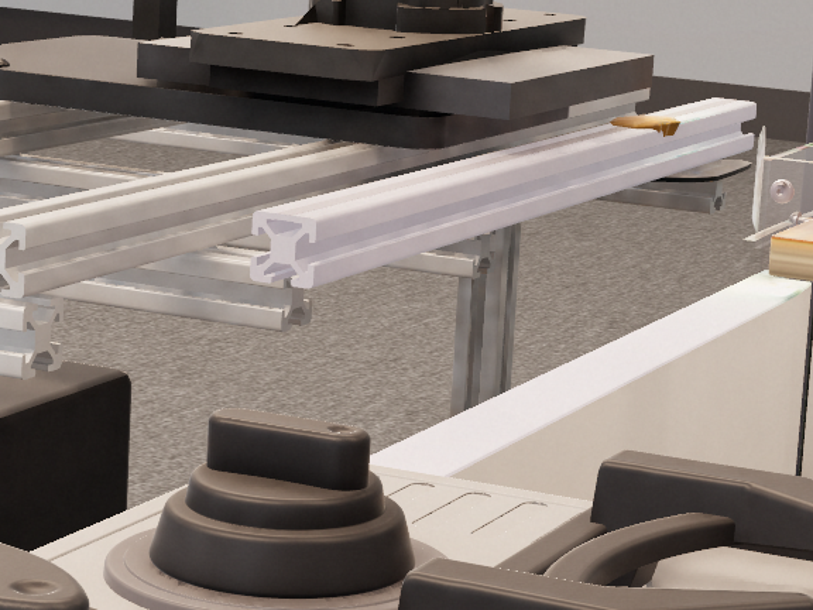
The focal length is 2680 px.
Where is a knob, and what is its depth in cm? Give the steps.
Location: (315, 511)
Edges: (176, 491), (407, 528)
Size in the image = sqrt((407 - 176)^2 + (528 - 491)^2) = 234 px
Actual size: about 3.3 cm
Distance = focal length * actual size / size in the image = 2680 * 3.3 / 234 = 37.8 cm
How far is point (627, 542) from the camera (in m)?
0.346
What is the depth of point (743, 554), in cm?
39.5
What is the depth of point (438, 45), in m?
0.905
